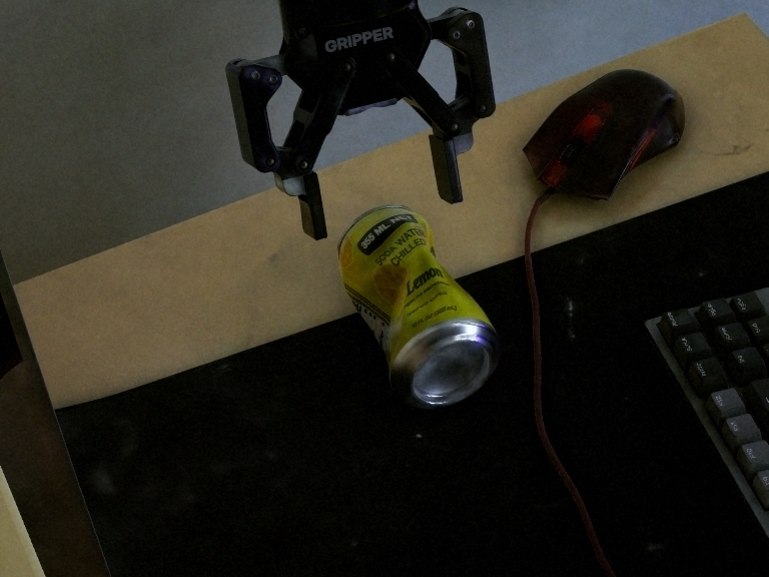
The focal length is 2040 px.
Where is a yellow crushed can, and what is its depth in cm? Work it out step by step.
Position in the image: (408, 320)
Edge pixels: (369, 210), (463, 399)
Size in the image = sqrt((463 - 369)**2 + (399 - 210)**2) = 211 px
Physical size ~ 12.6 cm
Depth = focal length * physical size / size in the image = 2040 * 12.6 / 211 = 121.8 cm
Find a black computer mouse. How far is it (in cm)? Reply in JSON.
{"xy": [603, 132], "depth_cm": 126.2}
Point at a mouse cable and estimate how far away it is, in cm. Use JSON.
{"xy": [527, 251], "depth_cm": 123.6}
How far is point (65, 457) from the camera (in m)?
0.54
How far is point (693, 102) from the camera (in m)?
1.32
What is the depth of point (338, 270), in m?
1.25
